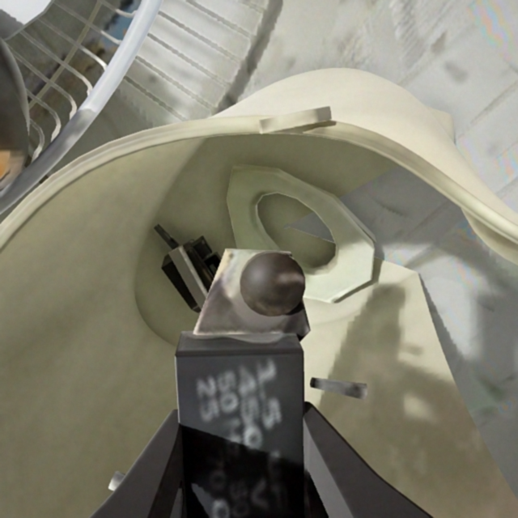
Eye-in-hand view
Lateral offset, tool tip to the cream plastic ring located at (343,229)?
a) left by 0.059 m b) right by 0.059 m
b
How far away from the fingertips is the black switch?
a) 0.135 m b) 0.470 m c) 0.073 m d) 0.252 m
a
Where is the white wire fan guard vertically relative to where my hand is pointing, in the wrist camera image?
a) up by 0.052 m b) down by 0.052 m
a
